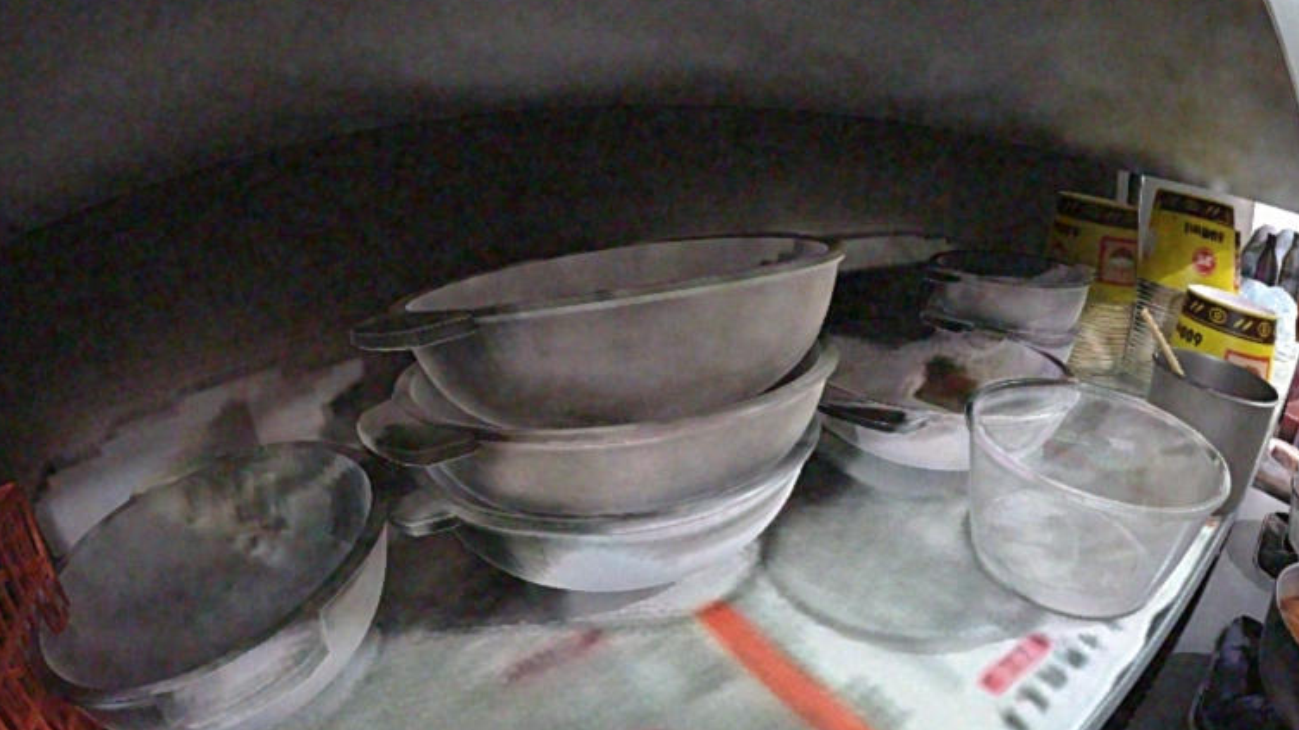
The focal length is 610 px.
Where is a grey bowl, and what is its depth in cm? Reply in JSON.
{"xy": [630, 351], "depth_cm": 19.1}
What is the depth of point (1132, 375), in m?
0.51
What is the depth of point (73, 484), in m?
0.26
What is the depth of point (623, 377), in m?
0.20
